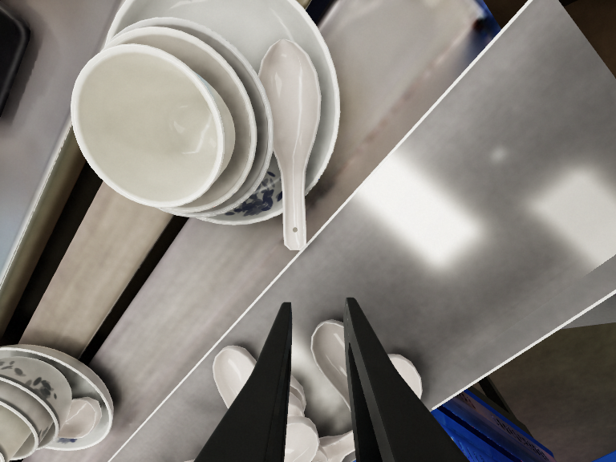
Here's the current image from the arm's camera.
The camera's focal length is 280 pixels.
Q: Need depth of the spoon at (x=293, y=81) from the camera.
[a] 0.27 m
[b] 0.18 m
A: [b] 0.18 m
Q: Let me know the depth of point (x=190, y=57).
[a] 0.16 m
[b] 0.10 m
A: [a] 0.16 m
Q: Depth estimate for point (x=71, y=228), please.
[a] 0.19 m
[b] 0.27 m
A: [b] 0.27 m
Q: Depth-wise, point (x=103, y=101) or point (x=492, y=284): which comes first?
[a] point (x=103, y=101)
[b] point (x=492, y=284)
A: [a] point (x=103, y=101)
